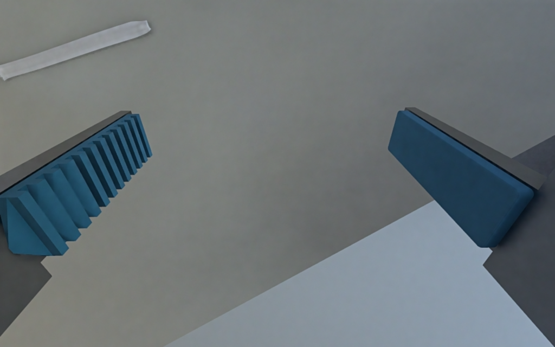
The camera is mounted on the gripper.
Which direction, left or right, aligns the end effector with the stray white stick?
Left, I think.
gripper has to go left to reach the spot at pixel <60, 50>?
yes
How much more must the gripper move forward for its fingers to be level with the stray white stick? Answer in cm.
Approximately 12.7 centimetres.
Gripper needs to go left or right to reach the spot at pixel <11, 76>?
From what I can see, left.
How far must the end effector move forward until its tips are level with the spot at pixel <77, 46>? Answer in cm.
Around 12.4 centimetres forward.
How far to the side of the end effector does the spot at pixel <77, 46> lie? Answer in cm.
About 14.6 centimetres left, I think.
